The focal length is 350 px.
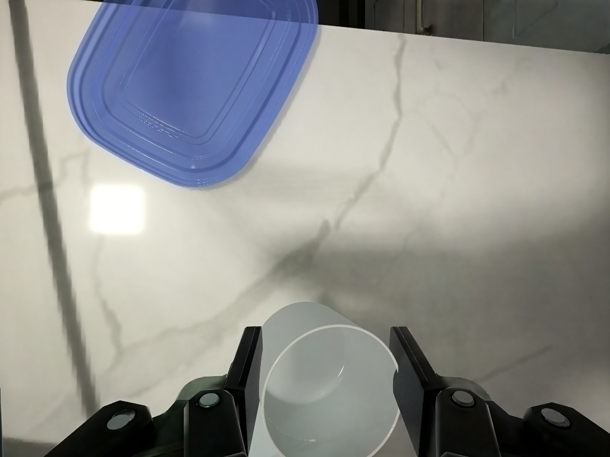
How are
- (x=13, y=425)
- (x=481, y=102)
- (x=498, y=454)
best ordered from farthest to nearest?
(x=481, y=102) → (x=13, y=425) → (x=498, y=454)

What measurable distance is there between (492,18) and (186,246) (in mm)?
535

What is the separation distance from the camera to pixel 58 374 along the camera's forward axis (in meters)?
0.213

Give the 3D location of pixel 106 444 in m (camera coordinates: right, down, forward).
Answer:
(-0.041, 0.044, 0.073)

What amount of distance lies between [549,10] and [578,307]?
1.147ft

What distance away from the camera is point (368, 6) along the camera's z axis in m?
1.035

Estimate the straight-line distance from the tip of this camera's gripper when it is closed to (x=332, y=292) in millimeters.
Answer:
107

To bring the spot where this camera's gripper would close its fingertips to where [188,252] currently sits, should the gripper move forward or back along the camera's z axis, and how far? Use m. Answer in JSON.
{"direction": "forward", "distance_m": 0.092}

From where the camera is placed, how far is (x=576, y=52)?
27.0 centimetres

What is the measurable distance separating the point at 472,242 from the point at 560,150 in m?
0.101

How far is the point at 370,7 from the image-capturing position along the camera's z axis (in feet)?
3.344

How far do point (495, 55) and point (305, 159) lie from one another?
16.3 cm

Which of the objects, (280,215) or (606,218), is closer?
(280,215)

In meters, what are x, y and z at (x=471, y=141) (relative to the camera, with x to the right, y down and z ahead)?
(0.121, -0.063, 0.256)

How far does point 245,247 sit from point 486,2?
0.536 m

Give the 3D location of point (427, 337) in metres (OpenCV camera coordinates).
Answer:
(0.087, 0.077, 0.250)

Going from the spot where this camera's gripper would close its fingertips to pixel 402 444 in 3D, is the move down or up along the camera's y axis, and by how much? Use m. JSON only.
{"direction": "down", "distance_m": 0.107}

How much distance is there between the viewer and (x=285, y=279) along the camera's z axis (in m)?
0.235

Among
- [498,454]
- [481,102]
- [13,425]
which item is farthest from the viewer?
[481,102]

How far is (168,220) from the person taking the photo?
224mm

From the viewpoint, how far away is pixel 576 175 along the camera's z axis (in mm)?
270

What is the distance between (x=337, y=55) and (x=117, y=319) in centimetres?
22.4

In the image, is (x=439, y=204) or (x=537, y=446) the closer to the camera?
(x=537, y=446)

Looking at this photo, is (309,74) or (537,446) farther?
(309,74)

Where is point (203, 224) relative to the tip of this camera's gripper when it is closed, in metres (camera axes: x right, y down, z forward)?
(-0.073, -0.047, 0.093)

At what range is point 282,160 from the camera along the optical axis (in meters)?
0.235

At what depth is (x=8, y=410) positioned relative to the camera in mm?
209
